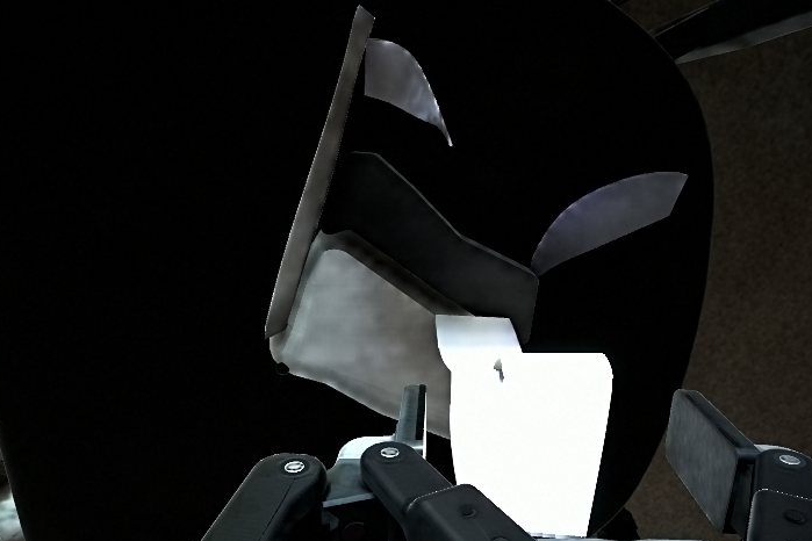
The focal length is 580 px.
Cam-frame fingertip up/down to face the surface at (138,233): up
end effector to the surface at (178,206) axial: 7.1 in
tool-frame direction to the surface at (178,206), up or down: up
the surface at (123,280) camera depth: 13.5 in
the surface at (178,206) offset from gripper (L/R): left by 7.1 in
